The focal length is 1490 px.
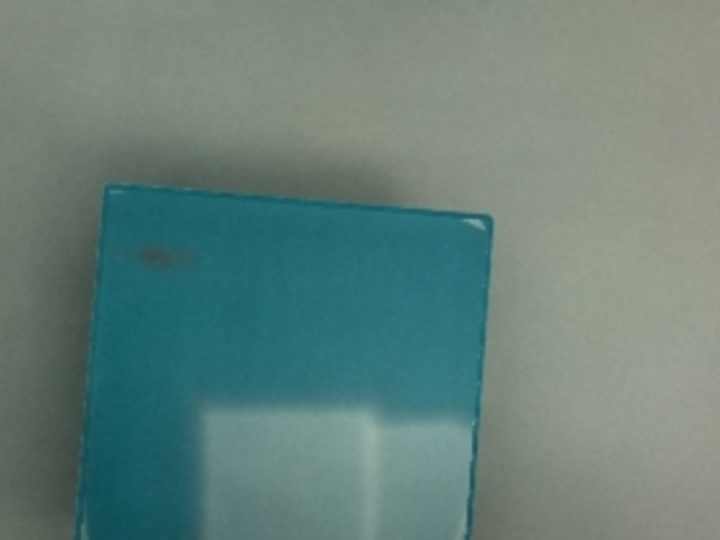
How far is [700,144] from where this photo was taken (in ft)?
0.64

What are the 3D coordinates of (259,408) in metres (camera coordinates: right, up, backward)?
(-0.010, -0.014, -0.147)

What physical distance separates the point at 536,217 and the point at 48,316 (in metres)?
0.06

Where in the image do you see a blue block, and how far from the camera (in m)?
[306,384], 0.147 m

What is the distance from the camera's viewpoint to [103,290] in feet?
0.48

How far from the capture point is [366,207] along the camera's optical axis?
149 mm

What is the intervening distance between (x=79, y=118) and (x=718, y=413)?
0.09 metres

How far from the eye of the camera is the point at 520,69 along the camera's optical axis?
0.19m

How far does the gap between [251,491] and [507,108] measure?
2.70 inches

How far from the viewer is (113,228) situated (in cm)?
14.6

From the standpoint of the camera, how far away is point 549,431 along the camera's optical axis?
7.50 inches

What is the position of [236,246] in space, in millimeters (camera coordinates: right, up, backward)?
(-12, 2, -147)

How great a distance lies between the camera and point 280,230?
0.485ft

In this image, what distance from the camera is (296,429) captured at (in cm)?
14.7
